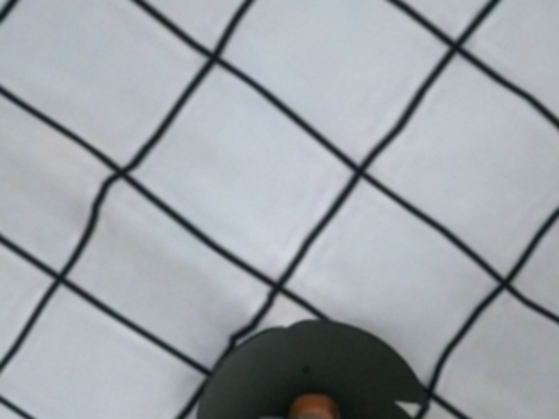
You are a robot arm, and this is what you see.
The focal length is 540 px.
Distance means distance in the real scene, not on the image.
The vector from point 332,219 to point 204,326 has a length of 44 mm.
Relative to the camera, point 204,326 sits at a depth of 142 mm.
The estimated depth of point 473,209 from the camera is 138 mm.
The camera sees point 368,407 at a depth of 131 mm.
The range from the camera to point 497,349 is 141 mm.
